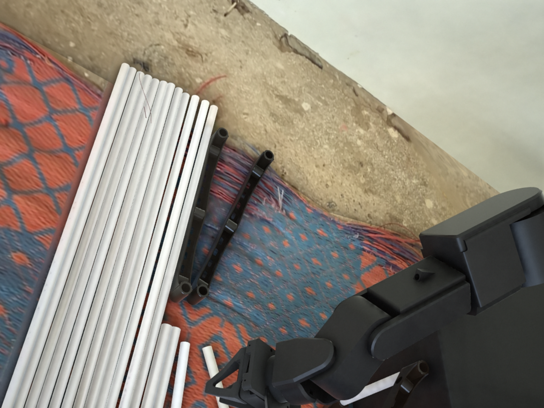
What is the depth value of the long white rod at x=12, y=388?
About 1003 mm
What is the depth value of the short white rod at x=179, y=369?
About 1127 mm
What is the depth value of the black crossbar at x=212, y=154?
About 1311 mm
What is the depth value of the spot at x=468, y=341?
About 1106 mm
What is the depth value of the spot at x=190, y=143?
About 1308 mm
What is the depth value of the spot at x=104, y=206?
About 1174 mm
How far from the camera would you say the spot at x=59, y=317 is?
About 1071 mm
